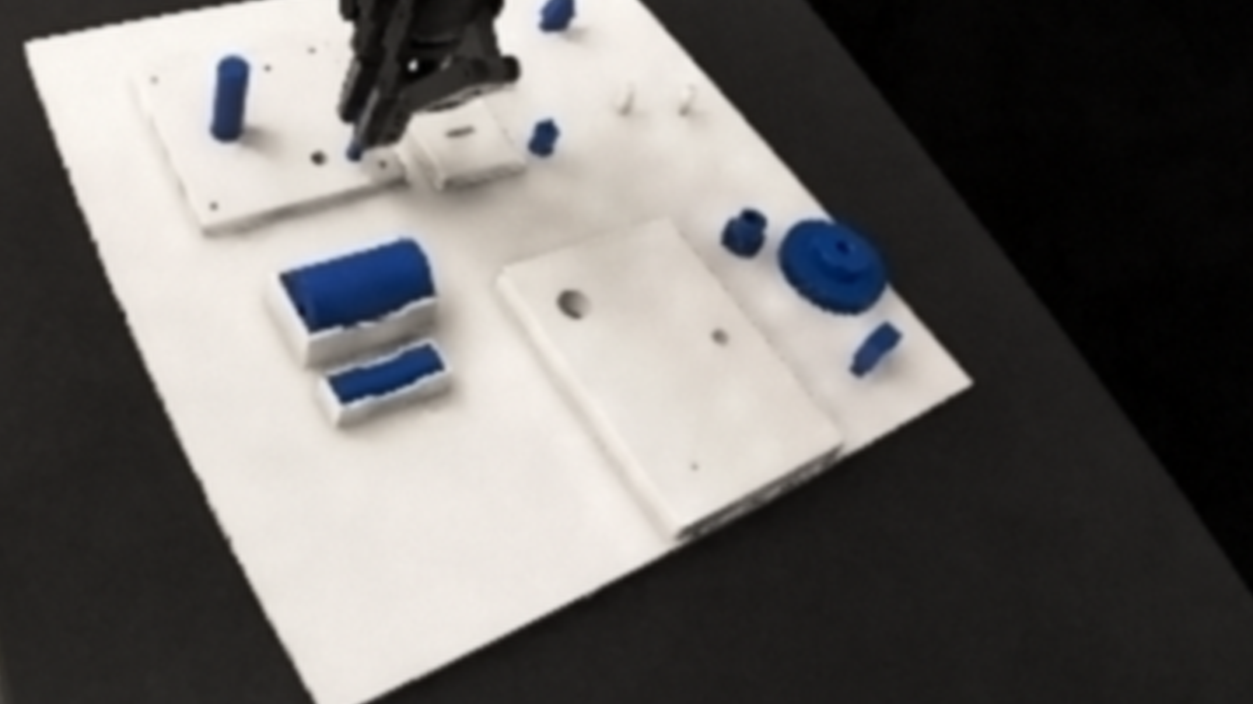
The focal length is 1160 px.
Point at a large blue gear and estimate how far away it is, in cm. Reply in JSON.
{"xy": [838, 253], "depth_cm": 62.1}
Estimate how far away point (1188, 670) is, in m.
0.543
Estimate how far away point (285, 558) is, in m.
0.408
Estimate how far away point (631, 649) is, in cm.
44.7
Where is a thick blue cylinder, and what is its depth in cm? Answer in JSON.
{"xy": [386, 292], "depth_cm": 48.0}
